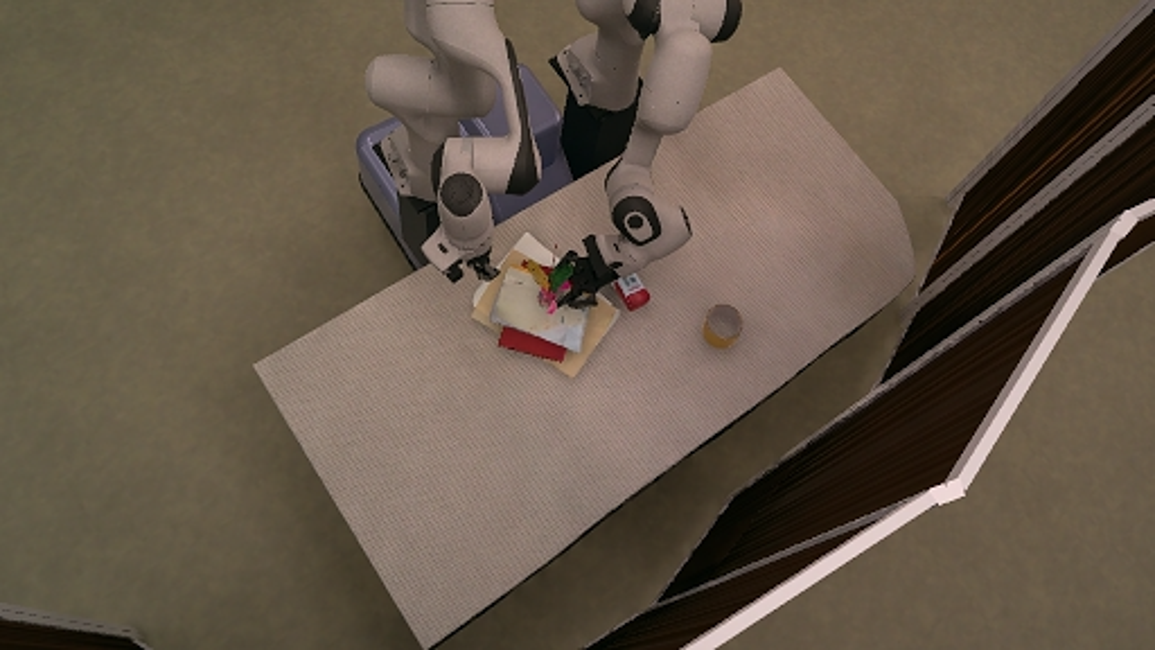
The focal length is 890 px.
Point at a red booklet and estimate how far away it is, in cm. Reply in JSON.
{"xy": [508, 335], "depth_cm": 191.7}
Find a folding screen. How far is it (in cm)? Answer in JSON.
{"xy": [1052, 168], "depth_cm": 225.7}
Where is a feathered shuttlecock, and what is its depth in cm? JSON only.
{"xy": [560, 278], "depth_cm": 184.5}
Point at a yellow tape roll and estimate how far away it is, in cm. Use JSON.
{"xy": [707, 330], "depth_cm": 196.0}
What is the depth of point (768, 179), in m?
2.176
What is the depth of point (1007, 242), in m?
2.331
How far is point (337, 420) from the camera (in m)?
1.824
